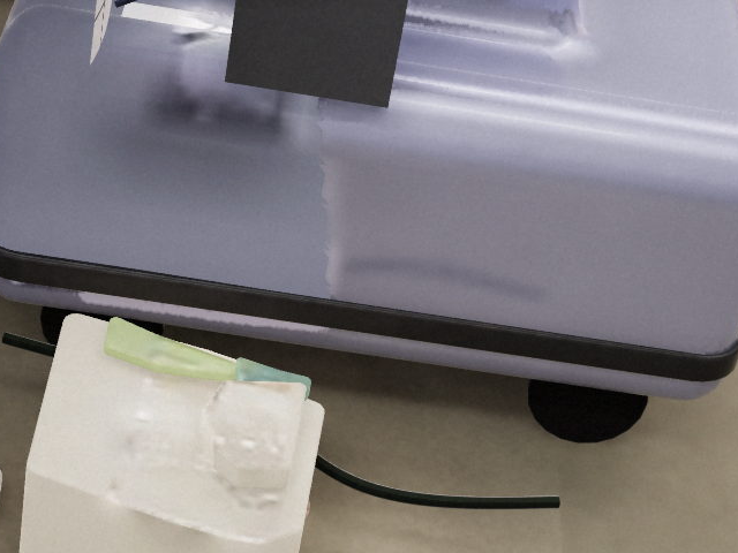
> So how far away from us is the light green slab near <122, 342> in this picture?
The light green slab near <122, 342> sits about 1.82 m away.
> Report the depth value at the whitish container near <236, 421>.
1.73 m, roughly.
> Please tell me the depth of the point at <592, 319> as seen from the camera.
Roughly 1.90 m.
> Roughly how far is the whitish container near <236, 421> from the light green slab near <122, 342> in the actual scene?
roughly 0.15 m
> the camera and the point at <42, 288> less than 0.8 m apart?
no
